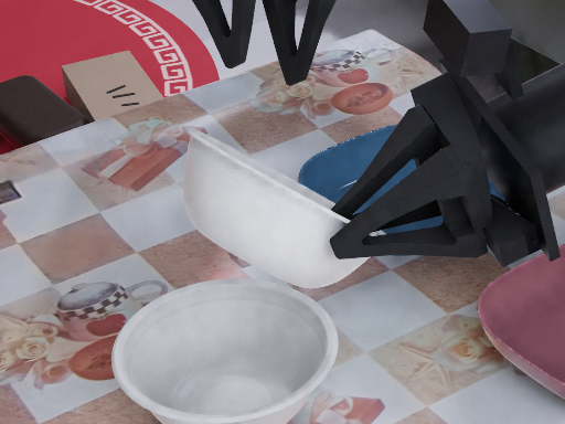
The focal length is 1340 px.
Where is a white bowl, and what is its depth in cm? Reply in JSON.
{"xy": [223, 204], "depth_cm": 69.2}
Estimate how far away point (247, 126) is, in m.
1.10
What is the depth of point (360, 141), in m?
1.03
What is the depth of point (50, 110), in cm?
150.8
